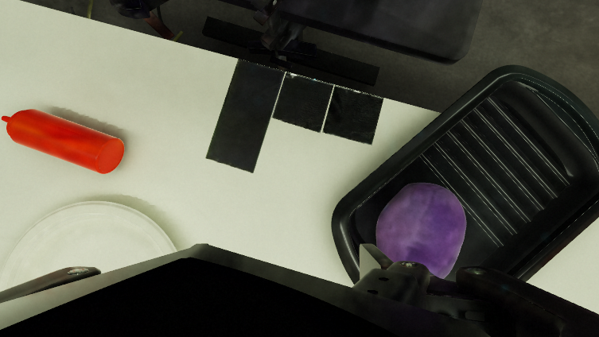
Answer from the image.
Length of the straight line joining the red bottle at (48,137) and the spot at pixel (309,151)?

23.4 cm.

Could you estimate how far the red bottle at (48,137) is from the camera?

25.3 cm.

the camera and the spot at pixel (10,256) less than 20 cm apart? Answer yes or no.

No.

